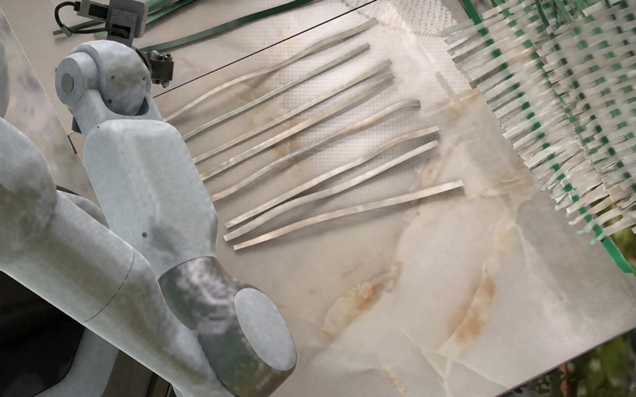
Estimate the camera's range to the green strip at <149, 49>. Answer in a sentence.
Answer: The depth is 181 centimetres.
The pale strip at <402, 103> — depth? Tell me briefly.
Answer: About 178 centimetres.
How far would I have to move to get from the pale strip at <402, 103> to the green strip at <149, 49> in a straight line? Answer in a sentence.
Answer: They're about 37 centimetres apart.
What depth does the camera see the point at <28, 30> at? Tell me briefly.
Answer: Depth: 182 centimetres.
